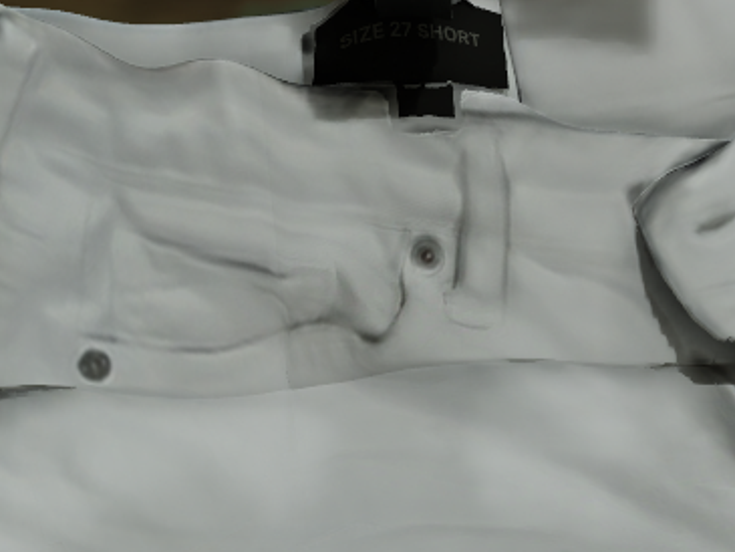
From the viewpoint of this photo, pixel (719, 391) is 0.622 m away.
The estimated depth of pixel (141, 274) from the camera is 0.601 m.
From where the picture was taken, pixel (603, 148) is about 0.624 m away.
The camera is separated from pixel (152, 160) by 0.596 m.
The photo places pixel (37, 315) at a depth of 0.585 m.
Measured from the camera, pixel (37, 274) is 0.586 m away.
In this image, the depth of pixel (65, 146) is roughly 0.587 m.
Taking depth into account, pixel (603, 148) and pixel (65, 146) are 0.154 m apart.
